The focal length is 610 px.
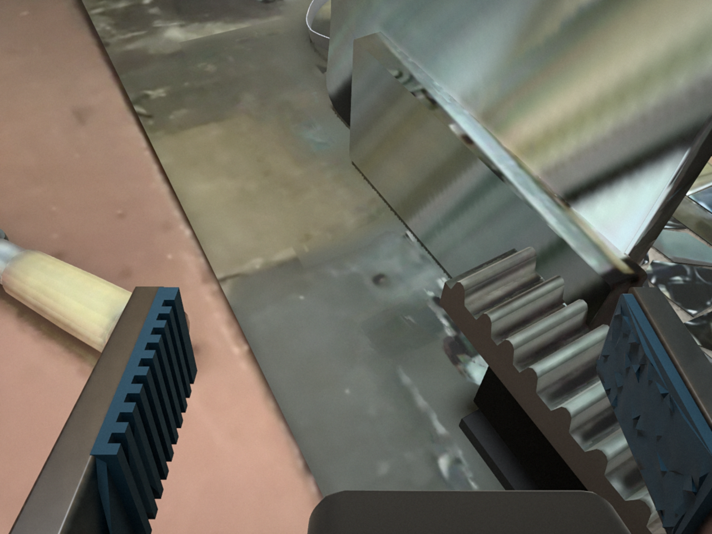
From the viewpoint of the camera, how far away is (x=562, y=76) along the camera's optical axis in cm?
28.3

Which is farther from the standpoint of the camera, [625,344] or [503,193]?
[503,193]

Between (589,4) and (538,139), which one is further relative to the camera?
(538,139)

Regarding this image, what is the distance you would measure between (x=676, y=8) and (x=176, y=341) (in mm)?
213

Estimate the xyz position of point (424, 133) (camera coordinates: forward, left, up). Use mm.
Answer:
(370, -41, 81)

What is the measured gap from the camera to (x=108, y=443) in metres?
0.092

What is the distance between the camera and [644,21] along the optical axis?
0.235 meters

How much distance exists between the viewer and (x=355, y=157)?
46.9cm

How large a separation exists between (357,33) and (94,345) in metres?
0.274

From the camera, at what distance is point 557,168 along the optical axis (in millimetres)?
310

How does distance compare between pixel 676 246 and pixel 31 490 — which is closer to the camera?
pixel 31 490

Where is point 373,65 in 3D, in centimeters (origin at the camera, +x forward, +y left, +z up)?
(38.9, -1.1, 12.8)

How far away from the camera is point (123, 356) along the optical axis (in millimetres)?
108

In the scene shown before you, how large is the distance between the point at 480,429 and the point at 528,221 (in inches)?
4.66

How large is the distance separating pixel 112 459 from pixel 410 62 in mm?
338

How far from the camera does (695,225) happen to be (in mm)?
446

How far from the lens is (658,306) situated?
0.118 m

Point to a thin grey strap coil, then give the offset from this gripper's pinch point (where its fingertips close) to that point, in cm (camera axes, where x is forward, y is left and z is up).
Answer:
(322, 43), offset (42.2, 3.9, 21.6)
